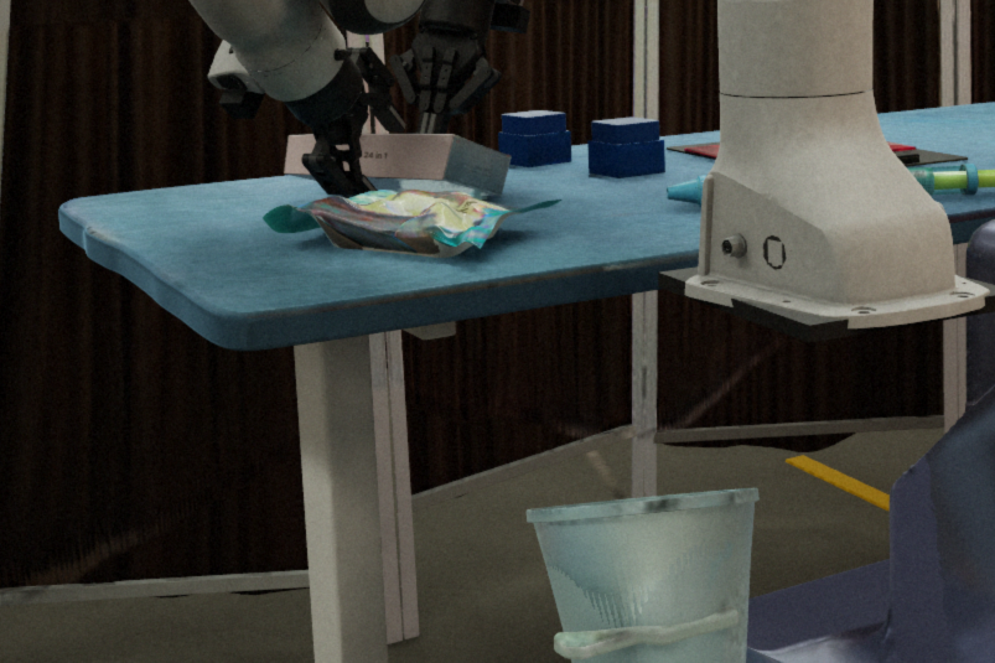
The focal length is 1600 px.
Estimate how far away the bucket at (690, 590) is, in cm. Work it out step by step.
Actual span ≈ 15.7 cm
Edges: (549, 575), (749, 575)
Span in the image = 749 - 549 = 200 px
Depth = focal length · actual span / span in the image = 1600 · 15.7 / 200 = 125.6 cm
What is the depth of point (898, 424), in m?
2.585
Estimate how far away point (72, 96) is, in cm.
211.2
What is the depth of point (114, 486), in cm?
222.6
